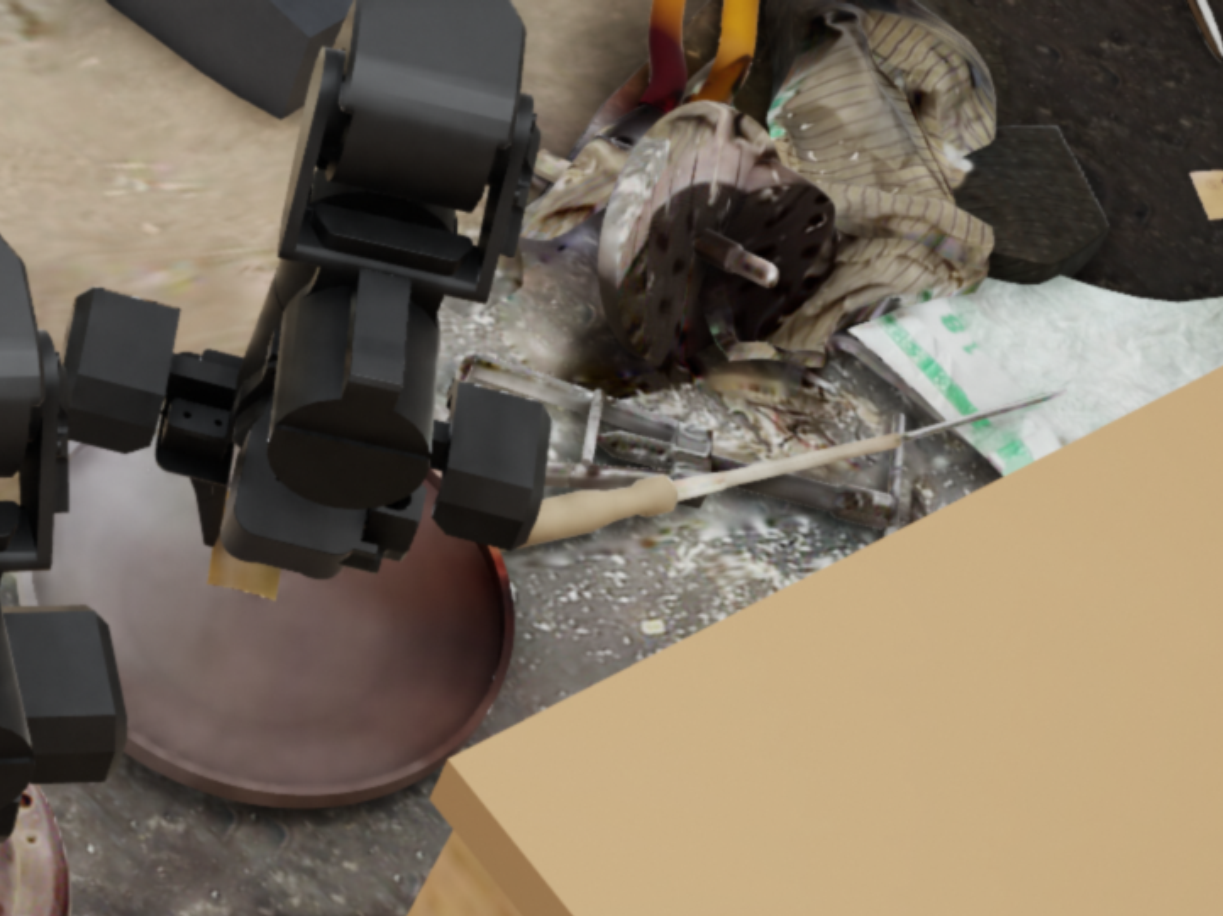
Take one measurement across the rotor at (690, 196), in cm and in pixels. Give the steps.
Physical span: about 11.6 cm
Opposite edges: (685, 358), (693, 101)
Apparent span = sqrt((693 - 685)^2 + (358 - 101)^2) = 257 px
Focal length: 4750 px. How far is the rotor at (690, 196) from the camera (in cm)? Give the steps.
Depth = focal length * physical span / apparent span = 4750 * 11.6 / 257 = 214.4 cm
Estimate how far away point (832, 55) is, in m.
2.133
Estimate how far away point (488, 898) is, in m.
1.191
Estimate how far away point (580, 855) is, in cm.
115.9
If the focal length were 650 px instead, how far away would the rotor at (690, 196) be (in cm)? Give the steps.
Depth = focal length * physical span / apparent span = 650 * 11.6 / 257 = 29.3 cm
